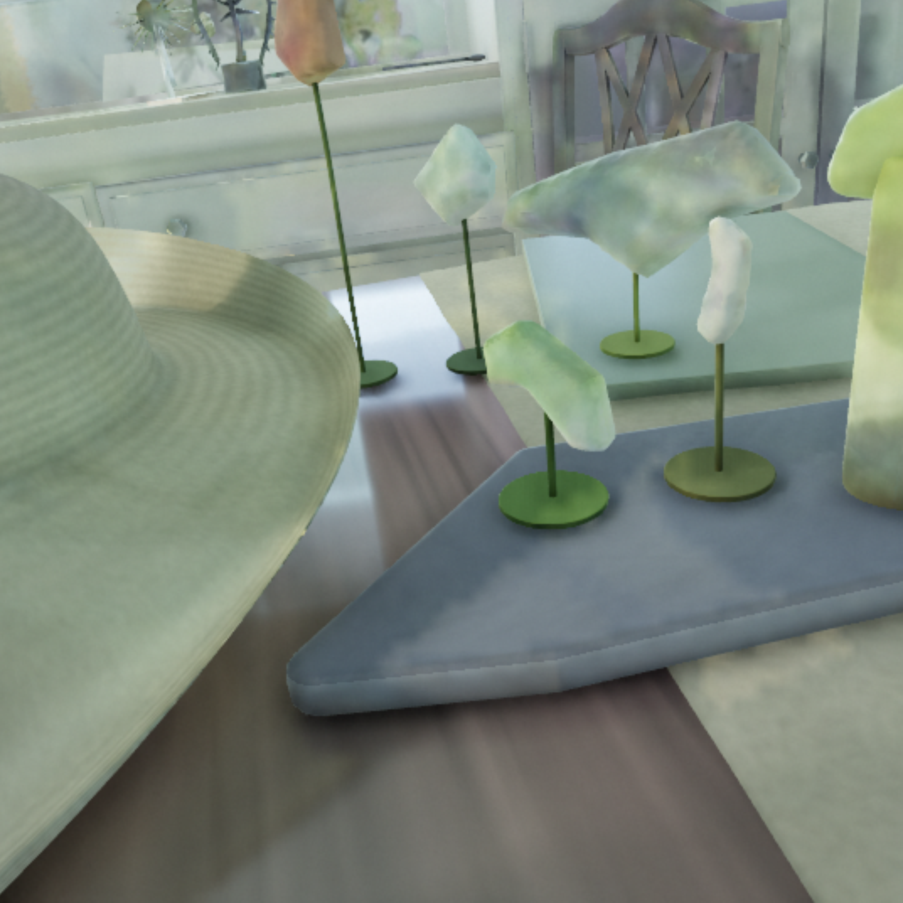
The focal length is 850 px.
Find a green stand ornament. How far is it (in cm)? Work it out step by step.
Location: (583, 497)
Opposite edges: (543, 326), (563, 528)
Span in pixels = √((563 - 543)² + (528 - 326)²) = 203 px
True span ≈ 5.6 cm
Depth = focal length × true span / span in pixels = 850 × 5.6 / 203 = 23.4 cm
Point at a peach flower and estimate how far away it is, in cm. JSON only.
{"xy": [310, 53], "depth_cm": 33.1}
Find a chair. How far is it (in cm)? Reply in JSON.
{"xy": [678, 17], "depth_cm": 119.1}
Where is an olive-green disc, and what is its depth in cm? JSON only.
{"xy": [696, 469], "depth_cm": 25.6}
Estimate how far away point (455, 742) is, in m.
0.189
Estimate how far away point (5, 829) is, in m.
0.154
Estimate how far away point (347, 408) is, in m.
0.248
